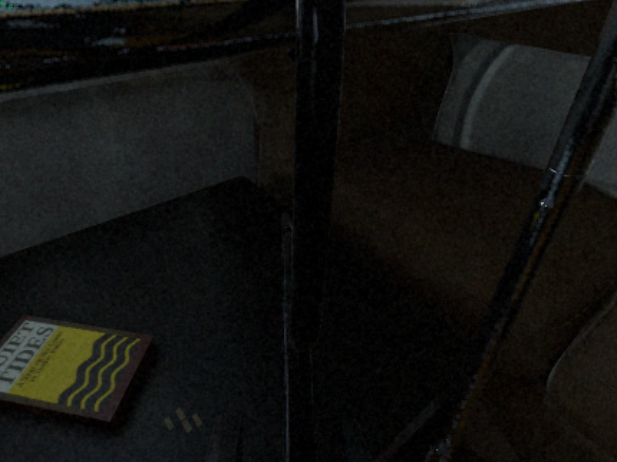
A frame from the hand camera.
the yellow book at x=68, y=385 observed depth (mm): 408
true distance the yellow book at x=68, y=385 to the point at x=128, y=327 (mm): 98
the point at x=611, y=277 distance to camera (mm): 649
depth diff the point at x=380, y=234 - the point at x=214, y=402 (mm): 296
